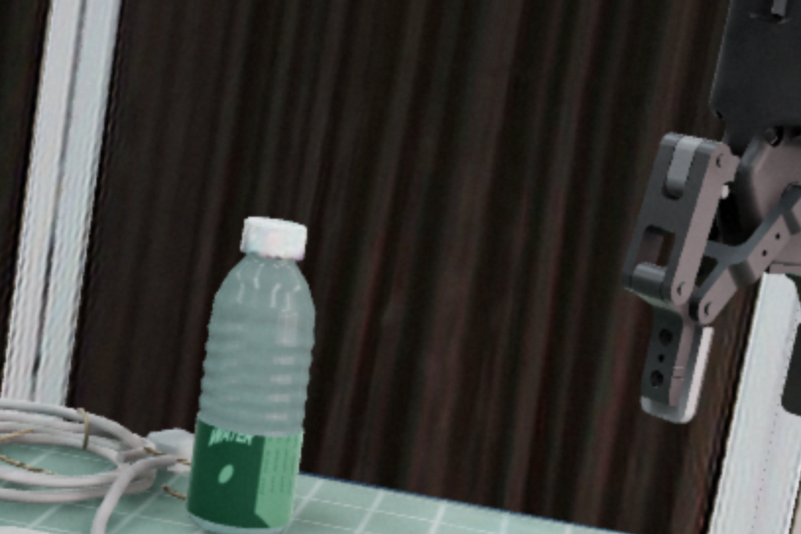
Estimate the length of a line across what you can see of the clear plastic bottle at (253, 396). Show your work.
Real size: about 5.4 cm
Edge pixels: (202, 389), (304, 403)
Apparent size = sqrt((304 - 202)^2 + (403 - 389)^2) = 103 px
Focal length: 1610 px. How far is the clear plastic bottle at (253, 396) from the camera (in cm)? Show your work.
Depth = focal length * real size / apparent size = 1610 * 5.4 / 103 = 84.4 cm
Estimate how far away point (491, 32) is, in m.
1.127
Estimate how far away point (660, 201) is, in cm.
58.1
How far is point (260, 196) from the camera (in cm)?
116.6
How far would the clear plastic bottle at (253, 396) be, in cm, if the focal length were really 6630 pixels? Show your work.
Depth = focal length * real size / apparent size = 6630 * 5.4 / 103 = 347.6 cm
